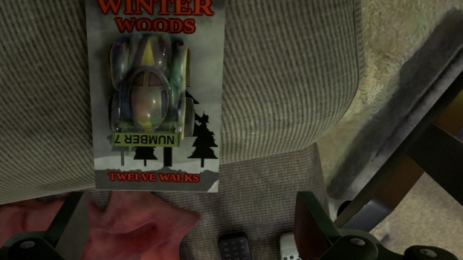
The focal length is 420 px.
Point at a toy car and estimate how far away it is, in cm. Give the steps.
Pixel: (159, 110)
Endpoints: (146, 31), (153, 146)
Size in the image = √((153 - 146)² + (146 - 31)²) = 115 px
Actual size ≈ 8.3 cm
Depth = focal length · actual size / size in the image = 420 · 8.3 / 115 = 30.3 cm
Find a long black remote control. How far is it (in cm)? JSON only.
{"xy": [235, 244], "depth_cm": 72.2}
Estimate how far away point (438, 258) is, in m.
0.12
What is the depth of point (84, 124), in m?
0.37
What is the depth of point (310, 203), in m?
0.16
